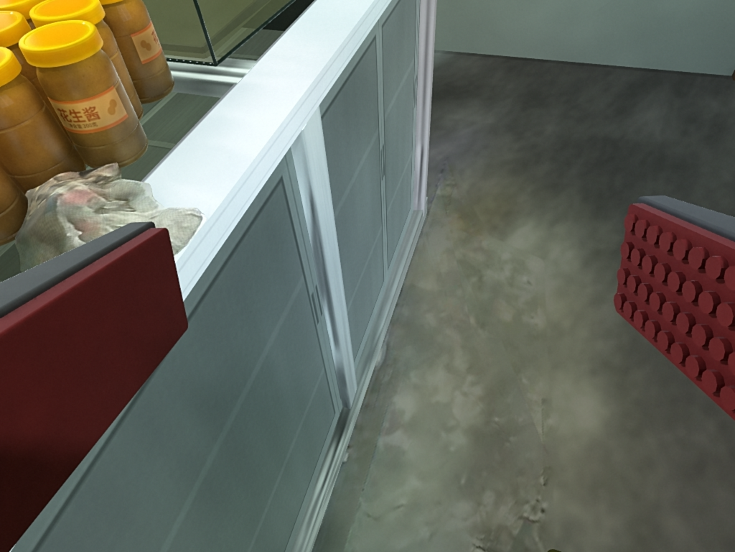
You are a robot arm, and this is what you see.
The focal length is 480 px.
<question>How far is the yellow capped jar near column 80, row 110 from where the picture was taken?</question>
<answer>Approximately 0.401 m</answer>
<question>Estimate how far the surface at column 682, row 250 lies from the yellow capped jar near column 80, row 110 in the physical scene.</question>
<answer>Approximately 0.457 m</answer>
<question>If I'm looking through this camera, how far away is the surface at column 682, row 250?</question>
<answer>Approximately 0.071 m</answer>
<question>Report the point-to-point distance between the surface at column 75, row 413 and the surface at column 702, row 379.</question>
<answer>Approximately 0.085 m</answer>
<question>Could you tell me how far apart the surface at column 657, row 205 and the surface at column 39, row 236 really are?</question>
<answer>Approximately 0.405 m</answer>
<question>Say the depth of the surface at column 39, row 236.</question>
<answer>Approximately 0.360 m</answer>
